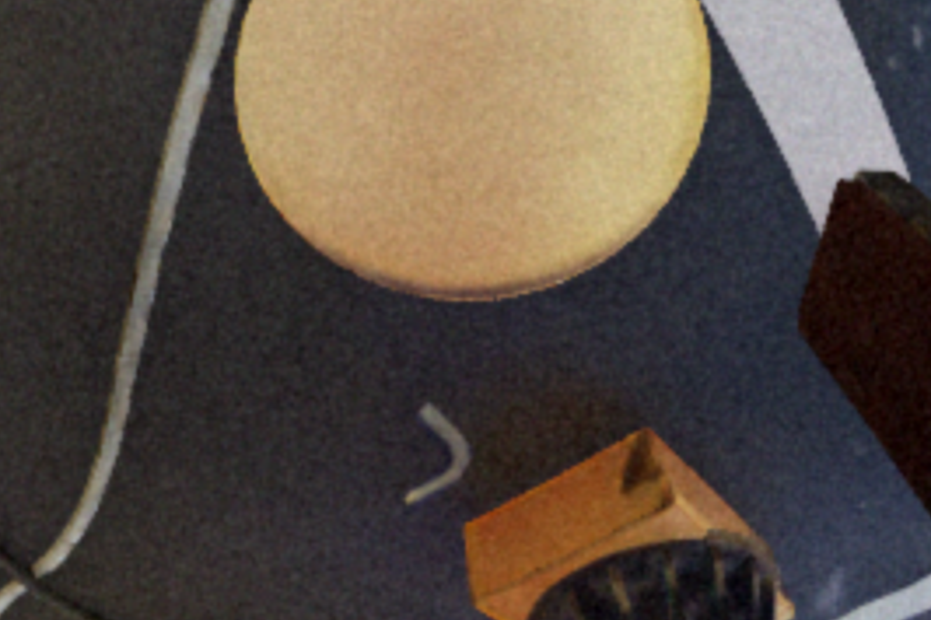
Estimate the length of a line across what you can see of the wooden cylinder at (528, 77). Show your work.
Physical size ≈ 7.2 cm
Opposite edges: (234, 77), (709, 77)
Apparent size = 709 − 234 = 475 px
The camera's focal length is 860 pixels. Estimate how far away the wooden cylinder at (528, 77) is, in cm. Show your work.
Distance = focal length × physical size ÷ apparent size = 860 × 7.2 ÷ 475 = 13.0 cm
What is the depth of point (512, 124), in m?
0.128
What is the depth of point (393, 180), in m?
0.133
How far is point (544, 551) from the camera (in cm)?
15.2
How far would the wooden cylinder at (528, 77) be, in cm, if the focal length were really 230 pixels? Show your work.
Distance = focal length × physical size ÷ apparent size = 230 × 7.2 ÷ 475 = 3.5 cm
